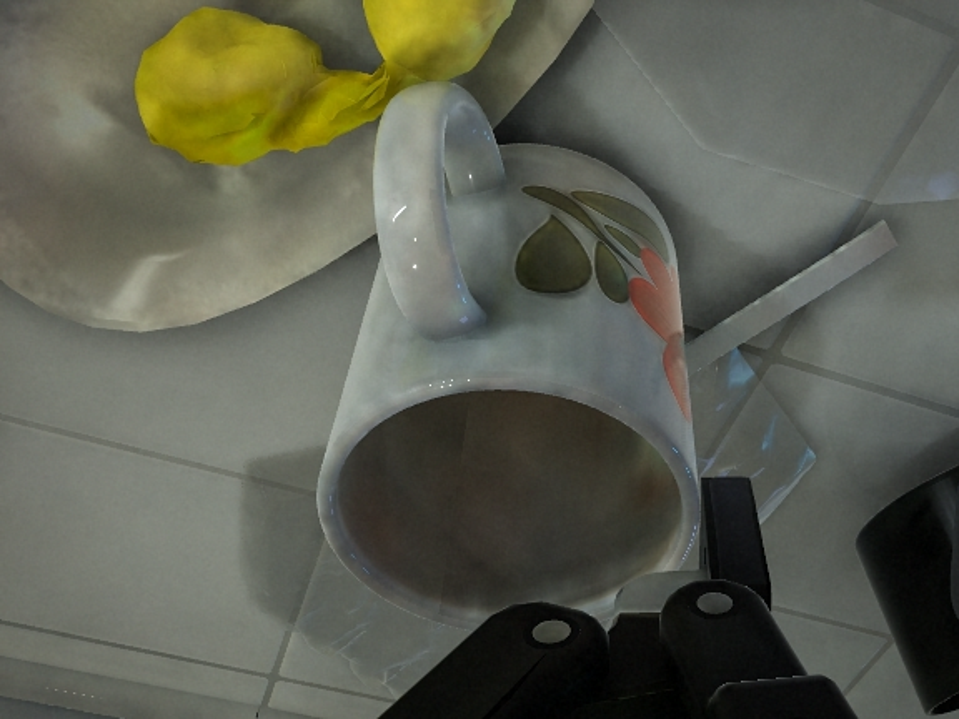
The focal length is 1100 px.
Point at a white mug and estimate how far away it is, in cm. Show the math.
Position in the image: (565, 345)
Edge pixels: (358, 339), (689, 395)
Size in pixels = √((689 - 358)² + (395 - 339)²) = 336 px
Actual size ≈ 7.6 cm
Depth = focal length · actual size / size in pixels = 1100 · 7.6 / 336 = 24.9 cm
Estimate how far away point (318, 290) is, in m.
0.322
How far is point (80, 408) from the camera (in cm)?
34.9
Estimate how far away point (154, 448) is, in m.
0.361
